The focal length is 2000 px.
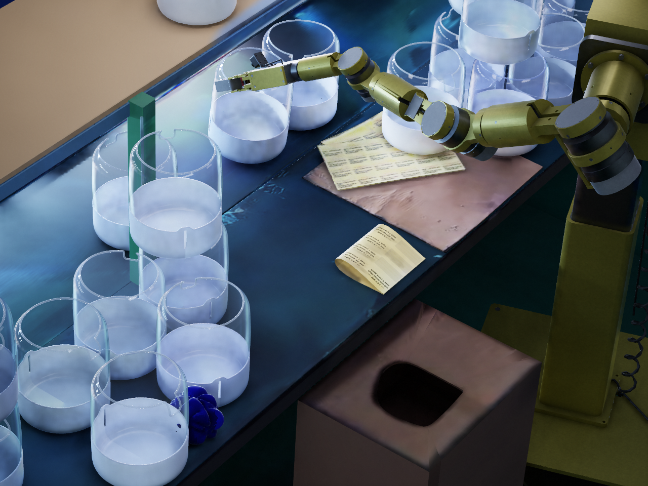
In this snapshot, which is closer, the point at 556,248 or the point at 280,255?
the point at 280,255

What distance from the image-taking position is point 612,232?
4.114 m

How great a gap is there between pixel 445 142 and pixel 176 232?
0.540 metres

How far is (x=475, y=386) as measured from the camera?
3.958m

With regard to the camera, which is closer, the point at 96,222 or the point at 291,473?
the point at 96,222

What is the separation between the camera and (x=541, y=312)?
517.4 centimetres

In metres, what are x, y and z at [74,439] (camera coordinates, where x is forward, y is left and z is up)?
(3.670, 0.458, -0.360)

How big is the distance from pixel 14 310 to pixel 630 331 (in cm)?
183.5

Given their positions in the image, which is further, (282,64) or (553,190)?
(553,190)

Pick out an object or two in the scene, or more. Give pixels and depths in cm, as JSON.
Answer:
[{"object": "folded yellow label sheet", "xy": [378, 239], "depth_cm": 412.1}, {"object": "brown sheet", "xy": [453, 200], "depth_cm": 429.3}, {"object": "clear white container", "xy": [147, 453], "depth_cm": 350.6}]

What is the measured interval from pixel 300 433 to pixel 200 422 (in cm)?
36.1

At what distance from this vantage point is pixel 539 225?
5.465 meters

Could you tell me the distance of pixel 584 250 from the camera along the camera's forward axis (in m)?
4.162

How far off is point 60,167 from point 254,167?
0.419 metres

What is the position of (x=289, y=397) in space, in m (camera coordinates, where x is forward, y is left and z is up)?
(3.812, 0.065, -0.295)

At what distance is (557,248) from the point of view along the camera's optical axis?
538.6 centimetres

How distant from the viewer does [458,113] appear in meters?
3.794

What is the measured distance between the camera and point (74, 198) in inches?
166.90
